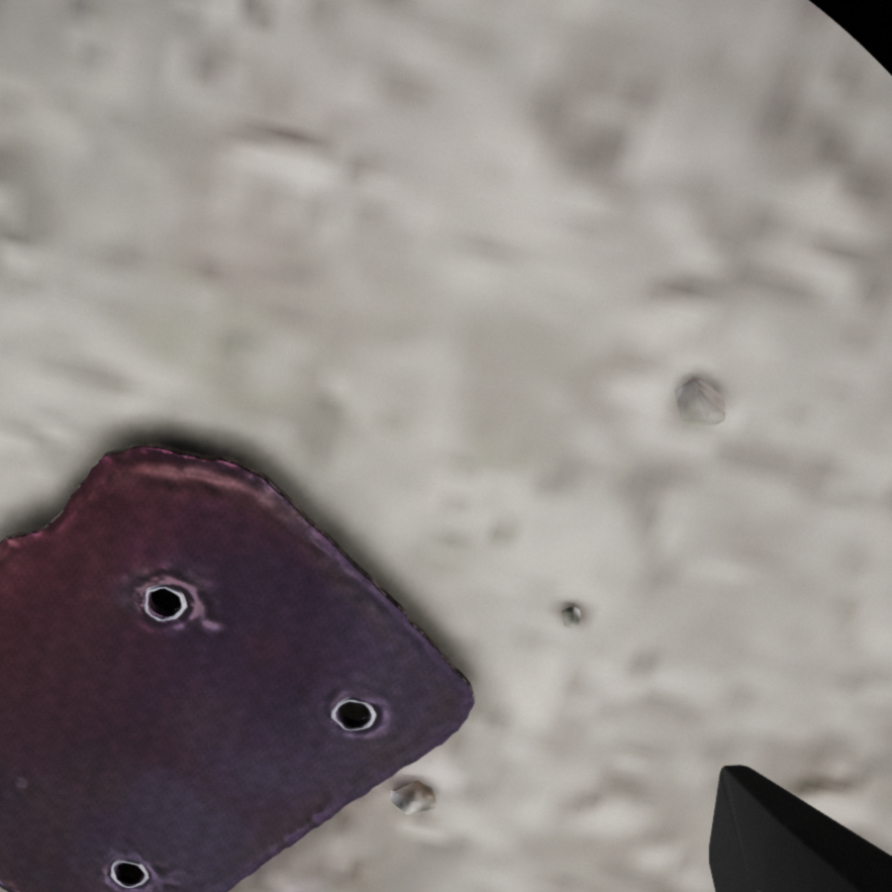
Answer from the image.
how far sideways is the dark maroon metal plate at 243,716 from the tool tip
Measure in centimetres.
4.0 centimetres to the left
Is the gripper lined up with point 139,279 to within 3.5 centimetres? (Y/N)
N
I need the offset from my fingertips to point 95,35 along my own left/right, up/down and forward/back axes. Measure in centimetres.
6.9 centimetres to the left; 7.6 centimetres up; 20.9 centimetres forward
Left or right: where is point 453,688 relative to the jaws?
right
Given the gripper's current pointing direction, how far ahead of the fingertips is point 139,279, in centimetres?
roughly 21.3 centimetres
Tell me how much farther the gripper must advance to line up with the dark maroon metal plate at 243,716. Measure in centimetres.
roughly 21.0 centimetres
